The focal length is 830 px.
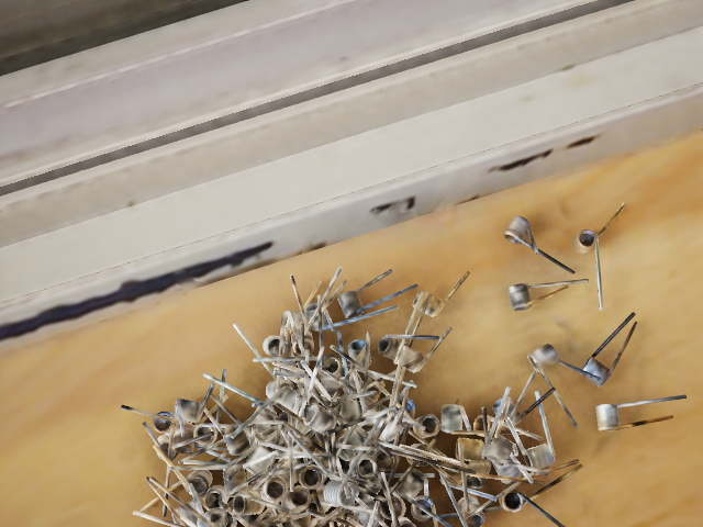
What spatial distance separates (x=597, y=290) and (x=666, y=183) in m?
0.029

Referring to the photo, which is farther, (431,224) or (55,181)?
(431,224)

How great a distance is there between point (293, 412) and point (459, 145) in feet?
0.222

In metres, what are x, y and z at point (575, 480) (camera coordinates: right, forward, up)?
(0.043, 0.159, -0.041)

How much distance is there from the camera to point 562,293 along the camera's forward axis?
0.557 ft

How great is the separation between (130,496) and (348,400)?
0.047 m

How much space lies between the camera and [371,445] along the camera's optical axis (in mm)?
151

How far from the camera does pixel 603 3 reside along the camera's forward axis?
6.52 inches

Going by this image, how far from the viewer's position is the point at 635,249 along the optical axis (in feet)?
0.565

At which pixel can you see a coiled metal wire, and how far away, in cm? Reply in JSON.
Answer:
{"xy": [335, 494], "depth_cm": 14.2}

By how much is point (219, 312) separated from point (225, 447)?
0.027 metres

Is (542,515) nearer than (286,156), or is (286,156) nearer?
(542,515)

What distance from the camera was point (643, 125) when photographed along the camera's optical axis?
16.7cm

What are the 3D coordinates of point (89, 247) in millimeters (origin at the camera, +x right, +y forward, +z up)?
(-55, 174, 3)

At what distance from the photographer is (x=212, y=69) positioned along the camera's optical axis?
14.4 cm

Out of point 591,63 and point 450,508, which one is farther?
point 591,63

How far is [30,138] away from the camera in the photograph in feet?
0.477

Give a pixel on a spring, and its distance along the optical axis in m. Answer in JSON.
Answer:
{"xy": [519, 230], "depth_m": 0.169}

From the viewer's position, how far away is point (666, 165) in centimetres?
17.8
